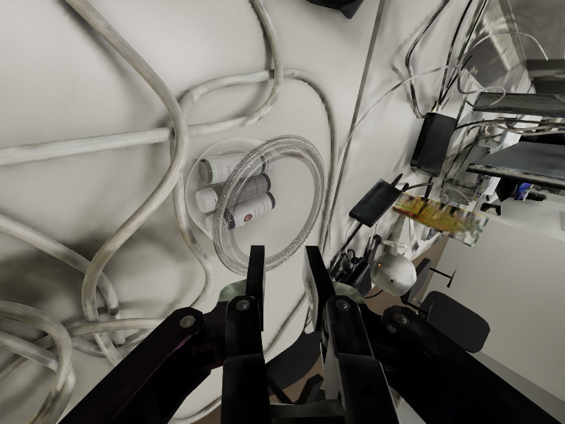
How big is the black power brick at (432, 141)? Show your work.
Actual size ≈ 14.3 cm
Endpoints: (423, 175), (441, 114)
Size in the image = √((441 - 423)² + (175 - 114)²) = 64 px
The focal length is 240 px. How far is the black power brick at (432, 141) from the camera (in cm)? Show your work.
Distance = focal length · actual size / size in the image = 240 · 14.3 / 64 = 53.6 cm
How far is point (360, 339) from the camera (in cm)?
7.6
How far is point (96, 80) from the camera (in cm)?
16.1
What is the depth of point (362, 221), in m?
0.45
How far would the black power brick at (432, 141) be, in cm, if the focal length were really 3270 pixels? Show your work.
Distance = focal length · actual size / size in the image = 3270 · 14.3 / 64 = 730.6 cm
